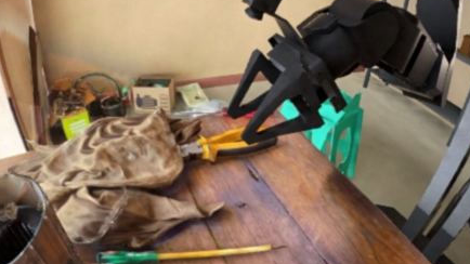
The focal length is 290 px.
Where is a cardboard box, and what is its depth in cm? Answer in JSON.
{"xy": [161, 87], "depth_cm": 206.2}
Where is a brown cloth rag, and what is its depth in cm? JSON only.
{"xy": [92, 169], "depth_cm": 36.6}
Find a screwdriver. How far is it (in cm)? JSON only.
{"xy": [111, 261], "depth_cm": 29.2}
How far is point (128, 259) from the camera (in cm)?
29.7
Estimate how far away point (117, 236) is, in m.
0.31
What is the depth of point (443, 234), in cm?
60.3
